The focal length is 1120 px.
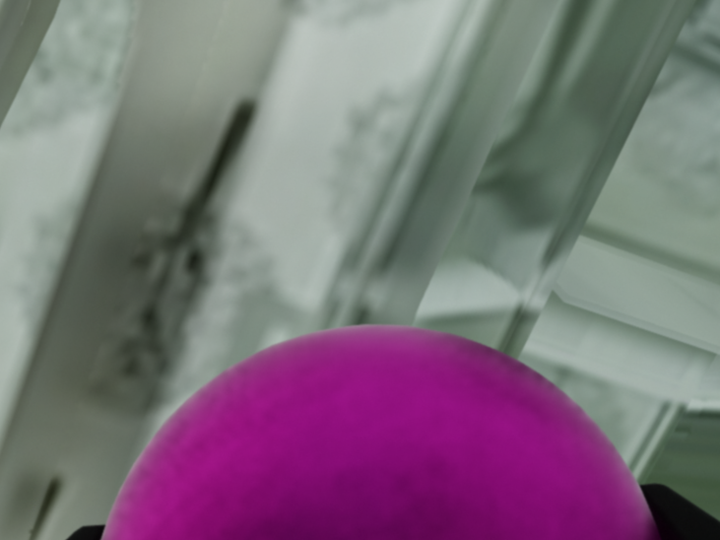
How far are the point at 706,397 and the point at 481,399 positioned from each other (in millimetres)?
169

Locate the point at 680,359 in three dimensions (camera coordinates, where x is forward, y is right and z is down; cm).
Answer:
(24.9, 7.1, 2.0)

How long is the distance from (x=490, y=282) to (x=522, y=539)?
4.59 inches

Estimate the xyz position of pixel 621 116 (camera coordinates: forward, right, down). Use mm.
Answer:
(175, 40, -24)

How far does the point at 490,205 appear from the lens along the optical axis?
214 millimetres

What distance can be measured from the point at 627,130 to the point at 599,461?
0.295 feet

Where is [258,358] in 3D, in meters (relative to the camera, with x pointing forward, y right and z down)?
(0.105, -0.009, 0.008)

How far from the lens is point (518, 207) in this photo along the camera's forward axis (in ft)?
0.658

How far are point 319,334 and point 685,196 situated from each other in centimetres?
14.8

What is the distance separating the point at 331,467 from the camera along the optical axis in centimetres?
8.8

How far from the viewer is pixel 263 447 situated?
91 millimetres

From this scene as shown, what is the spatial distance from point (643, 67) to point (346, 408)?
0.101 meters

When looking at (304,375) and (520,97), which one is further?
(520,97)

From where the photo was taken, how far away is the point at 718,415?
24.4cm

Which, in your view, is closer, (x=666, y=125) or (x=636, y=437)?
(x=666, y=125)

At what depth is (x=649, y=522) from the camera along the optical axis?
0.100 meters

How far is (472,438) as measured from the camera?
91mm

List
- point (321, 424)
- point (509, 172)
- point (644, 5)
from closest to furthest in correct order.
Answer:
point (321, 424), point (644, 5), point (509, 172)

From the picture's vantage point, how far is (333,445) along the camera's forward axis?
8.9cm

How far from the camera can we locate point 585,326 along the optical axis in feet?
0.793

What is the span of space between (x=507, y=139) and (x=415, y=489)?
138mm

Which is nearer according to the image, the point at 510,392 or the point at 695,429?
the point at 510,392

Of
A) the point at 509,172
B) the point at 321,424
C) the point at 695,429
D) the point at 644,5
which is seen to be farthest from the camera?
the point at 695,429
